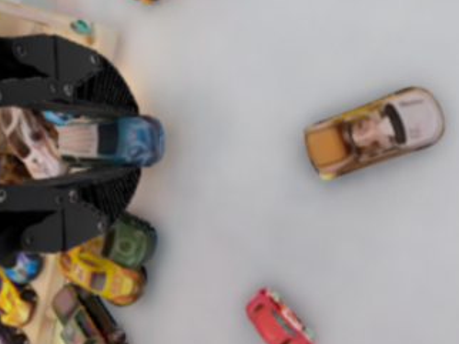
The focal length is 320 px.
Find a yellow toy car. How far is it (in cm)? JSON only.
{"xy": [3, 290], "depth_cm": 23.3}
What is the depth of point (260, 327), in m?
0.17
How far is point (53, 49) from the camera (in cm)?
11.9
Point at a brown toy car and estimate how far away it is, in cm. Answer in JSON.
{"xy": [344, 137], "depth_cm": 15.4}
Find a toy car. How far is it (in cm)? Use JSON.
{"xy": [87, 146], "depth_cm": 17.8}
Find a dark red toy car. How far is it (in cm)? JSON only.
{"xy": [91, 326], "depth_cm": 22.1}
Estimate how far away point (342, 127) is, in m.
0.15
